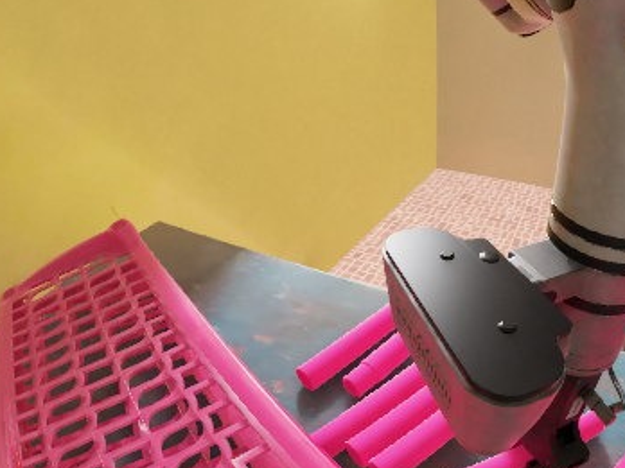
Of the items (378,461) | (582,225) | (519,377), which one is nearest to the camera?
(519,377)

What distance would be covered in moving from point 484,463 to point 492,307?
0.675 feet

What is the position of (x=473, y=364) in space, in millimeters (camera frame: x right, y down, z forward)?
(44, 37, 104)

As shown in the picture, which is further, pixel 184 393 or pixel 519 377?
pixel 184 393

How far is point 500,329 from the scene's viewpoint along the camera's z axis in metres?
0.114

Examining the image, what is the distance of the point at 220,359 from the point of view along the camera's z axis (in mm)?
360

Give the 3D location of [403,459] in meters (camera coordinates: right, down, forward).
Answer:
(0.063, 0.171, 0.270)

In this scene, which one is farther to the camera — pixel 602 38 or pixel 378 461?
pixel 378 461

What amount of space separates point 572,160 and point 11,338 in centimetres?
55.4

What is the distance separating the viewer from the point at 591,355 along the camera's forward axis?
6.09 inches

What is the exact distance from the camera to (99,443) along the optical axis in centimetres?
27.0

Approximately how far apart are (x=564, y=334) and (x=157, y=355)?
1.181 ft

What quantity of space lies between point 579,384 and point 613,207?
0.109 m

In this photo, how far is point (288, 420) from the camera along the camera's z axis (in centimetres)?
29.2

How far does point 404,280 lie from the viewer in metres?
0.145

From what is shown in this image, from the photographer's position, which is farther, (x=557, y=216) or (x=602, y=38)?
(x=557, y=216)

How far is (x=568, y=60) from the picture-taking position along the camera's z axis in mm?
123

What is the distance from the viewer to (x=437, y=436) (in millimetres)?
283

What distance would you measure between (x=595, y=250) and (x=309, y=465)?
0.749 ft

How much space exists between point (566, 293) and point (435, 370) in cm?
6.6

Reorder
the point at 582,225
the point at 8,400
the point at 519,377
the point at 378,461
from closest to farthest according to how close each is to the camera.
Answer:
the point at 519,377 → the point at 582,225 → the point at 378,461 → the point at 8,400

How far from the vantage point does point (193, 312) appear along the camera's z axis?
1.386ft

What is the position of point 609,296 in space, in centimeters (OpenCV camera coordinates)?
(12.3, 2.6, 13.7)
